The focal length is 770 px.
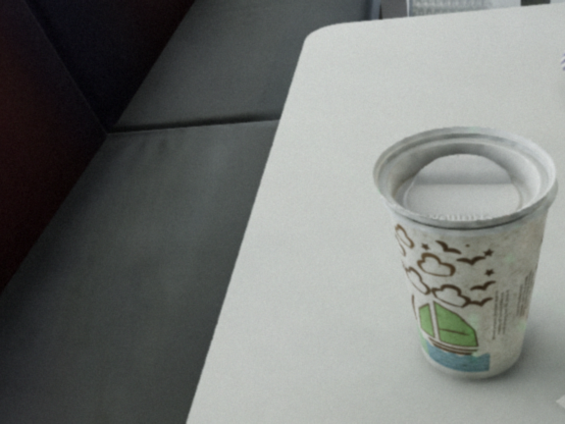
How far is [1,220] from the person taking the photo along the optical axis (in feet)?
3.506

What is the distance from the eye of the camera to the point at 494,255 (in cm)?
37.7

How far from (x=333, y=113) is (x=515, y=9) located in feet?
0.985

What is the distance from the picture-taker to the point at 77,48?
1.360 metres

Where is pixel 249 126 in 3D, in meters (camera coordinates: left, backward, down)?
(0.056, -1.317, -0.146)

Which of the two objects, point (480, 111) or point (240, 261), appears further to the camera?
point (480, 111)

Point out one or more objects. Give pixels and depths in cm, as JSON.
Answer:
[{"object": "paper cup", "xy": [462, 301], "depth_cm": 39.9}]

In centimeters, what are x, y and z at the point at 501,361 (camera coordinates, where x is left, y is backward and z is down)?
(-12.3, -43.2, 8.4)

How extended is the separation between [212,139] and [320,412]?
0.903m

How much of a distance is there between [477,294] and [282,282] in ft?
0.581

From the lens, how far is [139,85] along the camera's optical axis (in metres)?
1.537

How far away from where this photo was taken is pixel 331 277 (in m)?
0.536

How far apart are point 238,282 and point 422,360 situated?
0.151 m

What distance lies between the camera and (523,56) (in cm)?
78.1

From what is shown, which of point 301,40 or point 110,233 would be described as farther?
point 301,40

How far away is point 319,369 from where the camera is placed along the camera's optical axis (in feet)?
1.525

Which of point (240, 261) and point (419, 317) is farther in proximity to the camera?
point (240, 261)

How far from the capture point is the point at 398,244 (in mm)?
413
